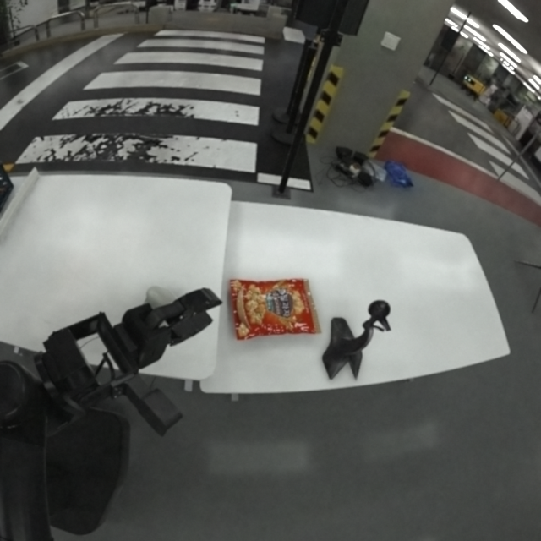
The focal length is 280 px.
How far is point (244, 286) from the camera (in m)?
0.703
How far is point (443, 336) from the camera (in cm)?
79.1
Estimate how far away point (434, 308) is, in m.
0.839
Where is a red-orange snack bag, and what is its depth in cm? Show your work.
Location: (281, 313)
Opposite edges: (232, 310), (314, 303)
Apparent size = √((314 - 232)² + (310 - 303)²) = 82 px
Actual size ≈ 21.3 cm
Depth = focal length · actual size / apparent size = 280 · 21.3 / 82 = 72.7 cm
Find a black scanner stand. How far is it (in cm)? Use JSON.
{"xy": [350, 345], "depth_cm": 65.8}
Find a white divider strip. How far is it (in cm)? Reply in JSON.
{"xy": [5, 227], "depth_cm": 60.3}
